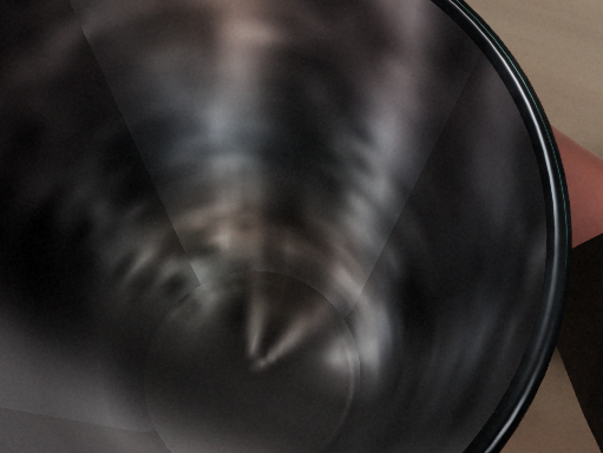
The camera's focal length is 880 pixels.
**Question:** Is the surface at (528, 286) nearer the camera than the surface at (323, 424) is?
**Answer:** yes

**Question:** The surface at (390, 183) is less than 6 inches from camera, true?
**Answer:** yes

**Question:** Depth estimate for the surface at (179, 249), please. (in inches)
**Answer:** about 5.8 inches

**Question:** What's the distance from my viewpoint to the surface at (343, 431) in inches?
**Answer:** about 5.8 inches

